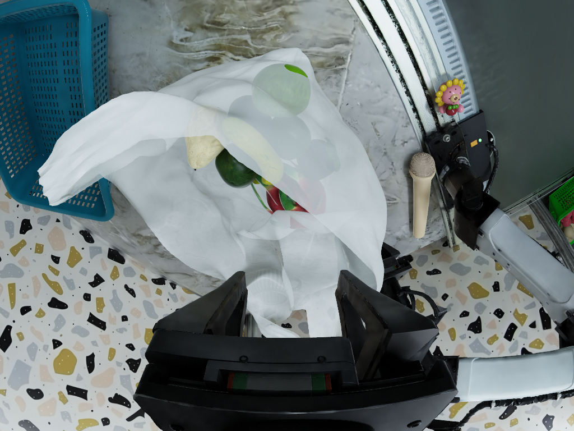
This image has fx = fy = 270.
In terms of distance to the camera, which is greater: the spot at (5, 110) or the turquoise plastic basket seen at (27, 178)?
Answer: the turquoise plastic basket seen at (27, 178)
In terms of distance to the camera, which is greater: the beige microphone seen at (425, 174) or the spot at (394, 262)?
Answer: the beige microphone seen at (425, 174)
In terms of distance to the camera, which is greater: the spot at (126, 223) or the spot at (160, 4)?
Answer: the spot at (126, 223)
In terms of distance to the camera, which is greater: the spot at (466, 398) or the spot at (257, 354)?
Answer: the spot at (466, 398)
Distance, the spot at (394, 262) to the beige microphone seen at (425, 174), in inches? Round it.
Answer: 7 inches
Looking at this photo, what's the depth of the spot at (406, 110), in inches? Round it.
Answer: 15 inches
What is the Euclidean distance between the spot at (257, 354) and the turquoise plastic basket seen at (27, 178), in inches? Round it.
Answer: 23 inches
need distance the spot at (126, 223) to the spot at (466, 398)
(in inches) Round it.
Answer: 27 inches
